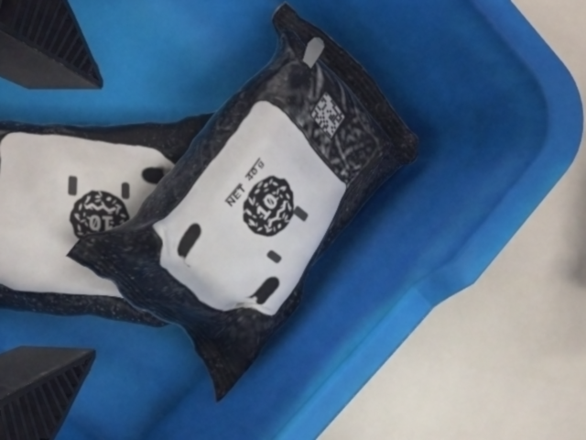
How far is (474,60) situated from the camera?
0.615 ft

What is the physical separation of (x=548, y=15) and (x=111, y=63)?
206 mm

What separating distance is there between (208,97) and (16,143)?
0.257ft

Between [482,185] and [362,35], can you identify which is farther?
[362,35]

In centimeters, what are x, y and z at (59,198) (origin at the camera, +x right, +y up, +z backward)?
(-8.4, 0.8, -19.5)

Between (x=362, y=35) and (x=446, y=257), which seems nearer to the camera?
(x=446, y=257)

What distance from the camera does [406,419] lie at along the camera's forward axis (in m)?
0.249

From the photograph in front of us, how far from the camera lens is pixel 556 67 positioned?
0.576 ft

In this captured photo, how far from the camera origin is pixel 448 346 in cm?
25.3

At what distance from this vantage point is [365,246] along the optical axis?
213 millimetres

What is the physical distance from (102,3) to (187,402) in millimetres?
168

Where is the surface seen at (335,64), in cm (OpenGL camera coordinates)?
(1.7, 6.3, -22.2)

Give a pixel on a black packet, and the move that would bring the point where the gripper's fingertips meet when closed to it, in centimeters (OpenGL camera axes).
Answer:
(259, 191), offset (6.3, 0.9, 0.6)

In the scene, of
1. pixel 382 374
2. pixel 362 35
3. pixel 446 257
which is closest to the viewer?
pixel 446 257

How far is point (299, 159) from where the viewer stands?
0.195 meters

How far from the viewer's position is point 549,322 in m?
0.262

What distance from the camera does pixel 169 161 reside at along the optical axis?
20.1 centimetres

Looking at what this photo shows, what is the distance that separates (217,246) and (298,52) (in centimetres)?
7.7
